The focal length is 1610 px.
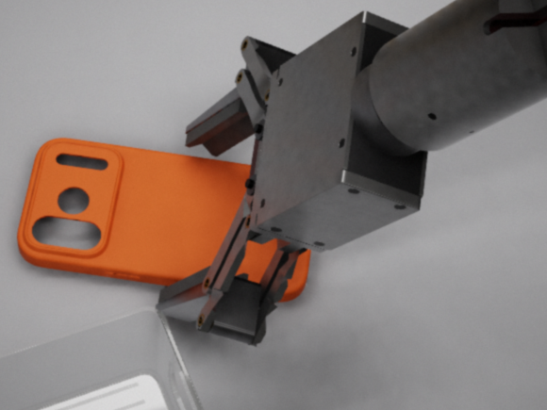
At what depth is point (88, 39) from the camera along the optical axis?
91.6 cm

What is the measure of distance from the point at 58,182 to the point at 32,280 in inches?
2.14

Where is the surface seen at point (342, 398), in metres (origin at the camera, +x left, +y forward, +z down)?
(-0.035, 0.819, 0.098)

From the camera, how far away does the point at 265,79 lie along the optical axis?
775mm

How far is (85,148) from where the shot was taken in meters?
0.864

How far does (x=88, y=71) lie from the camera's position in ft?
2.971

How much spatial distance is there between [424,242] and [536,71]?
292 mm

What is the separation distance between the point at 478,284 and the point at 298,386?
11.5 cm

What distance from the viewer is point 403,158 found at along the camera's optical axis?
2.231 feet

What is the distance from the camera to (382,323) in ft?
2.759

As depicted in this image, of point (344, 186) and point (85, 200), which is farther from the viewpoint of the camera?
point (85, 200)

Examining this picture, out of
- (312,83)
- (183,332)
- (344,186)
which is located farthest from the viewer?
(183,332)

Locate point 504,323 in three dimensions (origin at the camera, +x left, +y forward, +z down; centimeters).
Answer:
(-12.1, 84.6, 6.2)

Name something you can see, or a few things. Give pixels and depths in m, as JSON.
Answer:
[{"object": "orange phone case", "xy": [169, 230], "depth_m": 0.845}]

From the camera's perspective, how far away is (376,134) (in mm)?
667

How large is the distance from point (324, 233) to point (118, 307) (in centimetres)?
16.0

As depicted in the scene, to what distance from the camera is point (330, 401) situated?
0.817m

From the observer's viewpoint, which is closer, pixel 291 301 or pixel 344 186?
pixel 344 186
